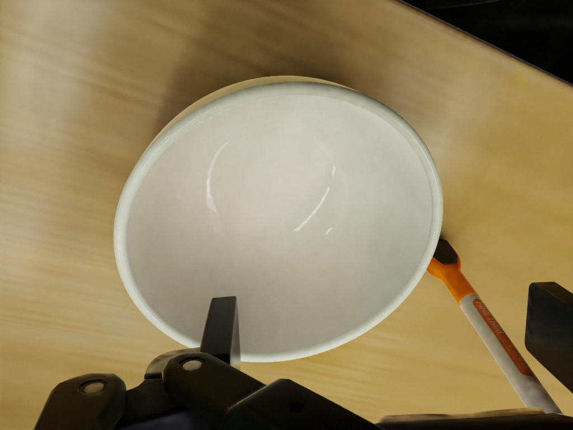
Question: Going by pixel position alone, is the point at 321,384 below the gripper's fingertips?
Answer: Yes

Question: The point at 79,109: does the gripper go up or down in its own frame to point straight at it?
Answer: Up

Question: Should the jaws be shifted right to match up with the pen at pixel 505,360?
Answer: Yes

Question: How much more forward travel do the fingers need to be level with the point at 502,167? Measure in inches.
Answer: About 4.7 in

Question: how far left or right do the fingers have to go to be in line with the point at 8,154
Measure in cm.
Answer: 14.6 cm to the left

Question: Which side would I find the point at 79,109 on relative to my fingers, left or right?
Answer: Left

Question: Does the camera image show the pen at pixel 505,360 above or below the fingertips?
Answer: Below

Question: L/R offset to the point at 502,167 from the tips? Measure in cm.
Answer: 9.3 cm to the right

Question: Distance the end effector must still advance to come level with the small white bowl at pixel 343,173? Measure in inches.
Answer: About 3.7 in

